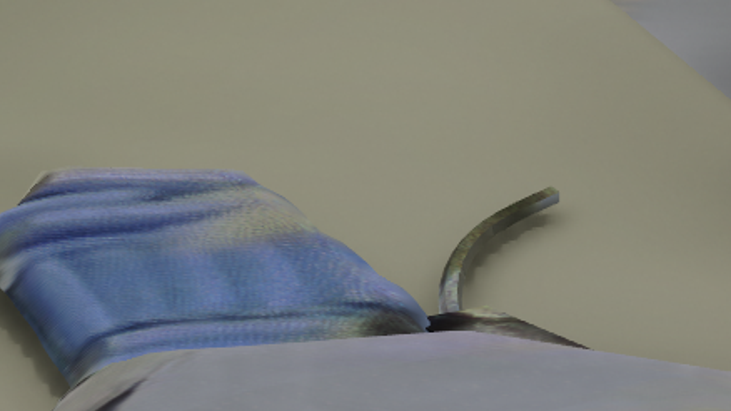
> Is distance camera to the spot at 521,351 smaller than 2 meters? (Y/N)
Y
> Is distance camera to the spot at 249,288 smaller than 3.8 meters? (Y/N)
Y
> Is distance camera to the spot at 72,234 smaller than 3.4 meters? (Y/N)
Y
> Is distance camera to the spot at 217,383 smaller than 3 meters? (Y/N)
Y
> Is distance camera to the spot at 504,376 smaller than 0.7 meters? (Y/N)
N
